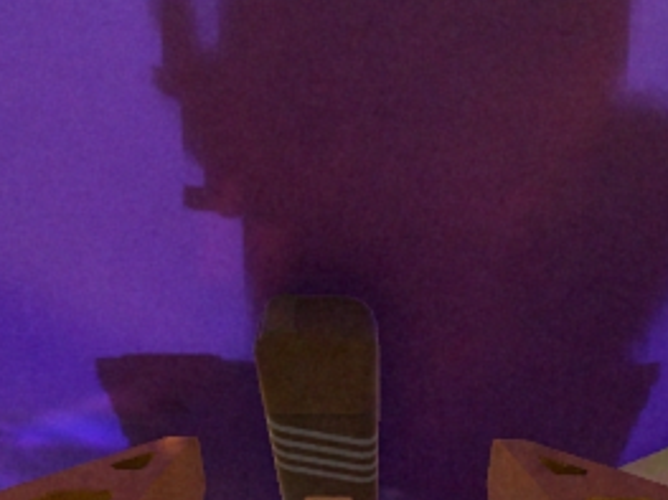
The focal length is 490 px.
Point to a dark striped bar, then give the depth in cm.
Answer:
(308, 346), 7.9 cm

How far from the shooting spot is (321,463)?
0.316ft

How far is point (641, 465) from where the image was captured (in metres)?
0.11

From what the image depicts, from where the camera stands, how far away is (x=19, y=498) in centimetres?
6.6

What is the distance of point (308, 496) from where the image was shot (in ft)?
0.34

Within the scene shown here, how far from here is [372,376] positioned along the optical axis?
83 mm
